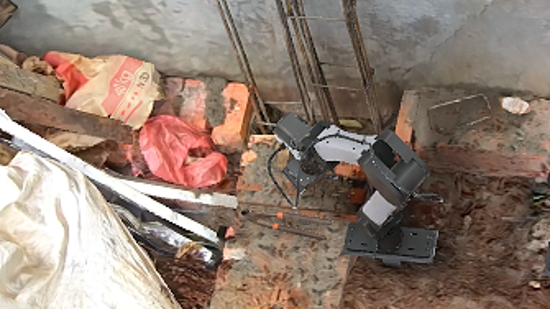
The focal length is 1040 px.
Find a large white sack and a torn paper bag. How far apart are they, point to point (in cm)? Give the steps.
Large white sack: at (50, 280), depth ≈ 218.7 cm
Torn paper bag: at (86, 92), depth ≈ 262.8 cm
Difference across the image ≈ 45.7 cm
Depth difference = 262.8 − 218.7 = 44.1 cm
Total distance = √(difference across the image² + depth difference²) = √(45.7² + 44.1²) = 63.5 cm
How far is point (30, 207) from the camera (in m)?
2.242
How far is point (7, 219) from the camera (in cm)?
221.2
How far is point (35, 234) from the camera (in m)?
2.234
